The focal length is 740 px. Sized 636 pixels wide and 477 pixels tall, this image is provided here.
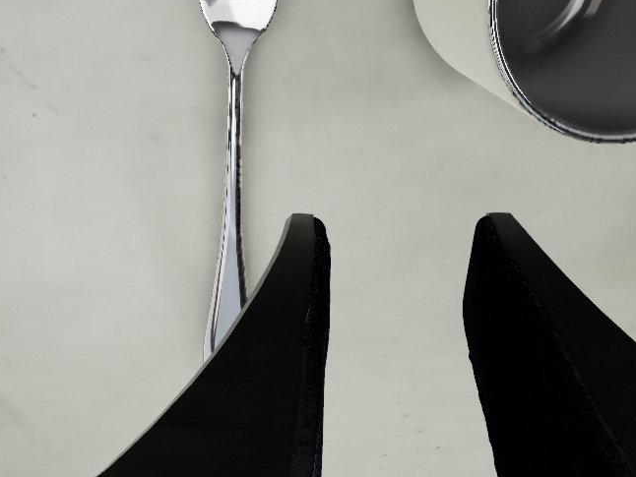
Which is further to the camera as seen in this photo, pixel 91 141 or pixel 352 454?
pixel 352 454

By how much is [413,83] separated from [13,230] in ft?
0.47

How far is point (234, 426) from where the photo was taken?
6.8cm

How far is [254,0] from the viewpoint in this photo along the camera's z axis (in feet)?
0.73

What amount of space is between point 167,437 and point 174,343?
210 millimetres

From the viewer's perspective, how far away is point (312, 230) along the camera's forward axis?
10.5cm

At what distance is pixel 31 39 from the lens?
0.22m

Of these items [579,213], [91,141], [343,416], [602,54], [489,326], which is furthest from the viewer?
[343,416]

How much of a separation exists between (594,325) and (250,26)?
0.556 ft

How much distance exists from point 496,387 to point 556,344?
0.02m

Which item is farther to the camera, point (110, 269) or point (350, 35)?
point (110, 269)

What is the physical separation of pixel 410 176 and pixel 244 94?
0.06 m

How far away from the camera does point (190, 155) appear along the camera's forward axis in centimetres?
24.4

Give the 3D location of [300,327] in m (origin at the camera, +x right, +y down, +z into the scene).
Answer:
(-0.002, 0.010, 0.084)

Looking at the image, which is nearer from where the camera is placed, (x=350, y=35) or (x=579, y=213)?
(x=350, y=35)

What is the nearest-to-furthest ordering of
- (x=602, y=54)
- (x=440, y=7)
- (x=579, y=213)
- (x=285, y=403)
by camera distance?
1. (x=285, y=403)
2. (x=440, y=7)
3. (x=602, y=54)
4. (x=579, y=213)

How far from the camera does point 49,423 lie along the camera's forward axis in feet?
0.92

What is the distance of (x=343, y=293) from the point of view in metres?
0.27

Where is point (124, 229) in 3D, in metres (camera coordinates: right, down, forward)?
(-0.066, -0.003, 0.252)

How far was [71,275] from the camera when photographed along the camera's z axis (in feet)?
0.84

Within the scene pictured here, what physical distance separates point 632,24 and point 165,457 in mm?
195

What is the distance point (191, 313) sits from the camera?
0.27 m

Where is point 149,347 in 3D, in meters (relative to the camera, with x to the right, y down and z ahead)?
(-0.062, 0.040, 0.271)
